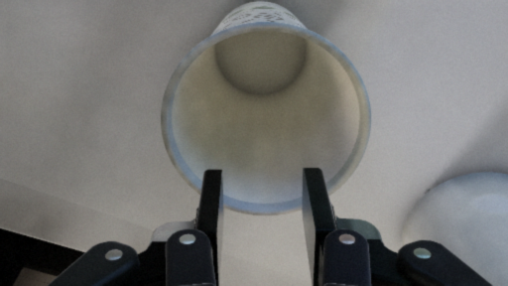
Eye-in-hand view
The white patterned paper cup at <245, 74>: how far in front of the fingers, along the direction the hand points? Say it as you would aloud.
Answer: One hundred fifty-two millimetres.
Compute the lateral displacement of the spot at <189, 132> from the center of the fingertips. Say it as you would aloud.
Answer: Thirty-four millimetres to the left.
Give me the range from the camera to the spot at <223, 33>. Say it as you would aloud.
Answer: Two hundred ten millimetres.
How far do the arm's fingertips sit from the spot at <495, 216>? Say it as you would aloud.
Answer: One hundred ninety-seven millimetres.
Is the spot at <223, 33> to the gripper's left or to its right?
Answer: Left.
